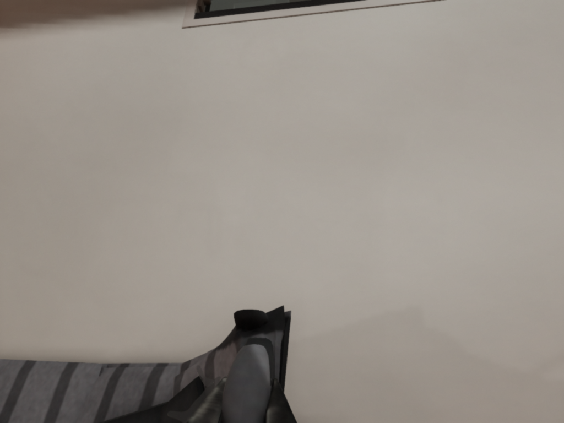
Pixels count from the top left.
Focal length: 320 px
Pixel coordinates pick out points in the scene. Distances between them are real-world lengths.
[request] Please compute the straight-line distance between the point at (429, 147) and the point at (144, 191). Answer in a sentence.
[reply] From the point at (429, 147) to the point at (144, 191) it is 0.22 metres.
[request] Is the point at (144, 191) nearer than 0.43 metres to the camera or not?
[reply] yes
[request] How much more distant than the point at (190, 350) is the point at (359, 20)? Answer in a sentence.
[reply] The depth of the point at (359, 20) exceeds that of the point at (190, 350) by 0.15 metres.
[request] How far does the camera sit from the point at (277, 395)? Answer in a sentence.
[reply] The z-distance from the camera to the point at (277, 395) is 0.09 metres.
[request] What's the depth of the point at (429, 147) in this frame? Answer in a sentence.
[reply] The point at (429, 147) sits 0.24 metres from the camera.
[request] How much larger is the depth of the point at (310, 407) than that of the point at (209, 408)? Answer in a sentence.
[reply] The point at (310, 407) is farther from the camera than the point at (209, 408) by 0.08 metres.
